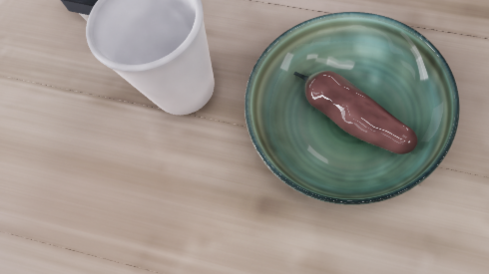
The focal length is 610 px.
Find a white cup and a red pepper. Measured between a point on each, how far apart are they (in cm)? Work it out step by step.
White cup: pixel (122, 32), depth ≈ 58.7 cm
Red pepper: pixel (378, 130), depth ≈ 56.7 cm
Gap in the image plane ≈ 26.1 cm
Depth gap = 58.7 - 56.7 = 2.0 cm
Total distance = sqrt(gap in the image plane^2 + depth gap^2) = sqrt(26.1^2 + 2.0^2) = 26.2 cm
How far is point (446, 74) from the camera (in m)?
0.576
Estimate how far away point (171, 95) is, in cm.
57.8
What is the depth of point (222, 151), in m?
0.613
